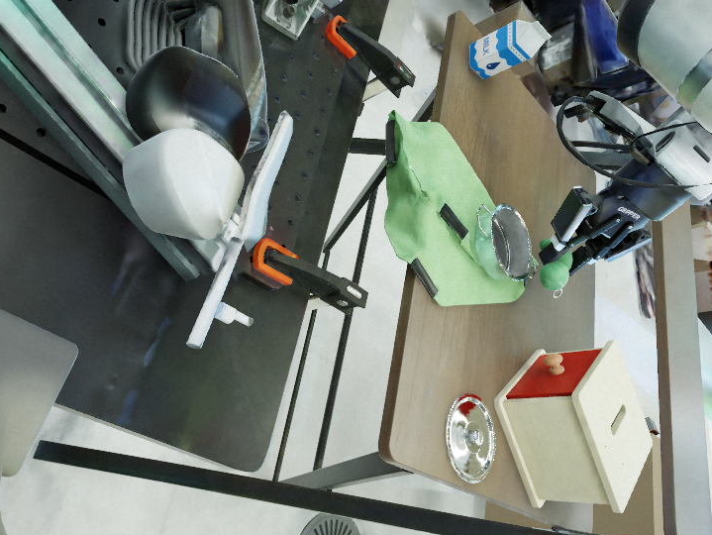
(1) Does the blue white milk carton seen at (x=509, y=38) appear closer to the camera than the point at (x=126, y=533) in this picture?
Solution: yes
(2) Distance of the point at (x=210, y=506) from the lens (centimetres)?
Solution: 123.0 cm
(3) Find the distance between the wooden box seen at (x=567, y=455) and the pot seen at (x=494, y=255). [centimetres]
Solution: 24.7 cm
